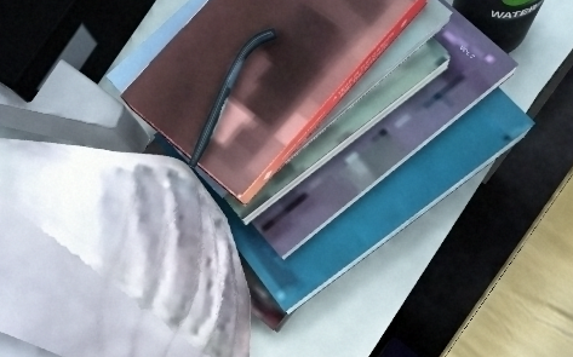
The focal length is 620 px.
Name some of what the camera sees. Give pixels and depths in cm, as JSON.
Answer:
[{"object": "stacked book", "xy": [319, 52], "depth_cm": 50.9}, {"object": "blue book", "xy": [431, 179], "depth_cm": 56.4}, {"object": "purple book", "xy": [366, 166], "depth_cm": 55.3}]

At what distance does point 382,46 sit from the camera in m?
0.519

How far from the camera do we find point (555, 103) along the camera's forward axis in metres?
1.387

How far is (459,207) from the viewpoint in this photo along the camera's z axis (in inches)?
24.73

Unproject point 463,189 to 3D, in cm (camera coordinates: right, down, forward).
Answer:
(17.4, 1.1, 63.3)

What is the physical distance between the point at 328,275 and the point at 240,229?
0.090 m

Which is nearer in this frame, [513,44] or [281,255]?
[281,255]

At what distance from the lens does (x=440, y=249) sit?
1.315 m

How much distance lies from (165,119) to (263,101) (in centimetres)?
8.2

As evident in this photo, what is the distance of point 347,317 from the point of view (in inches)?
23.83

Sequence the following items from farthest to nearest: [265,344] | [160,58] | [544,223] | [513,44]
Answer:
1. [513,44]
2. [265,344]
3. [544,223]
4. [160,58]

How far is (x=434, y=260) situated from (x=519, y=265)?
76.6 cm

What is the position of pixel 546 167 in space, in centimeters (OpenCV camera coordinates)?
(53.7, -2.1, 134.7)

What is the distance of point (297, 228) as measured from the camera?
542 millimetres

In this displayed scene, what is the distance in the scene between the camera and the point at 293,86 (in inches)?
19.79

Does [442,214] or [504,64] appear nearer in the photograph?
[504,64]

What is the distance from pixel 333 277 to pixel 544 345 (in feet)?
0.596

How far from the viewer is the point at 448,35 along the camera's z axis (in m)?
0.583
